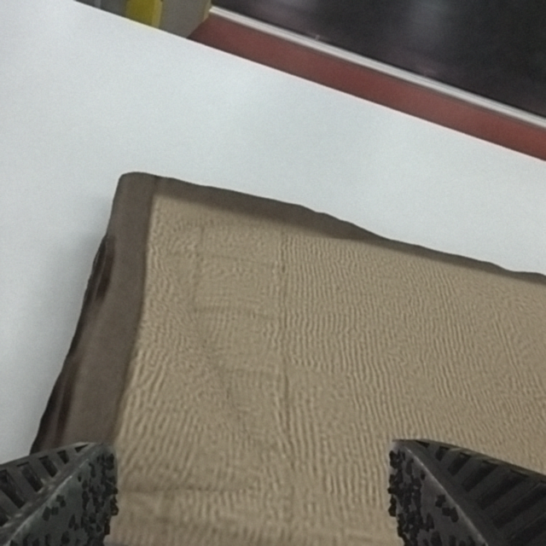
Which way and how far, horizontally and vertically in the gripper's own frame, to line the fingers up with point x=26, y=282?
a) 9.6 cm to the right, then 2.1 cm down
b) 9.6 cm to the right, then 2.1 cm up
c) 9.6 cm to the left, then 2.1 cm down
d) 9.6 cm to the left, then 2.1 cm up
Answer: c
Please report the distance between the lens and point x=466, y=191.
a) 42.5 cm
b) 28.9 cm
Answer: a
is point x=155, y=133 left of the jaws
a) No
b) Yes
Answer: b
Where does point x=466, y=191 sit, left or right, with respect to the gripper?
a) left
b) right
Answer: b
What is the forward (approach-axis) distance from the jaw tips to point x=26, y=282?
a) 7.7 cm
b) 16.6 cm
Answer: b
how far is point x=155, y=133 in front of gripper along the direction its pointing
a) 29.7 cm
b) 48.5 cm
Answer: a
